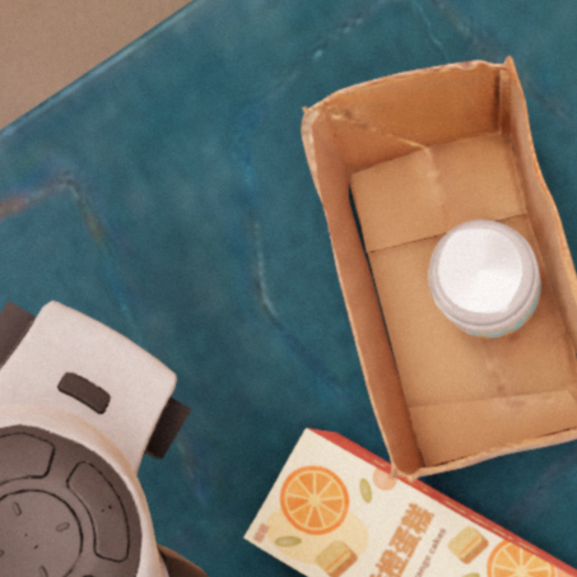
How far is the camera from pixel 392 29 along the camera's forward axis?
108.6cm

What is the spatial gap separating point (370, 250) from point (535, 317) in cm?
12.4

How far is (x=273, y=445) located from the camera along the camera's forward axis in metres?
1.063

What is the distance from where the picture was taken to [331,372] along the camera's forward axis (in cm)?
106.2

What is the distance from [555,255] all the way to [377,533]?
0.218 metres

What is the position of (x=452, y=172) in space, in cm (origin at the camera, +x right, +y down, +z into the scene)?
(11.4, -8.0, 105.5)

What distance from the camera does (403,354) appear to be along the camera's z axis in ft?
3.439

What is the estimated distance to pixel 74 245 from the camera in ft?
3.648

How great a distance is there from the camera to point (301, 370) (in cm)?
106.6

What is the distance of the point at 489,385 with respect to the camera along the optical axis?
1.033 metres

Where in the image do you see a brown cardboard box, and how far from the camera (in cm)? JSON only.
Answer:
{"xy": [422, 145], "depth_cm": 105.5}

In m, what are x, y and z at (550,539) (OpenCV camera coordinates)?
(0.178, 0.170, 1.016)

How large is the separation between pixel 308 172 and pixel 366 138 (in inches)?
3.21

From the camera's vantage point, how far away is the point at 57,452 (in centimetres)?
48.1

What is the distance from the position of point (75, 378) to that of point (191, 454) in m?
0.459
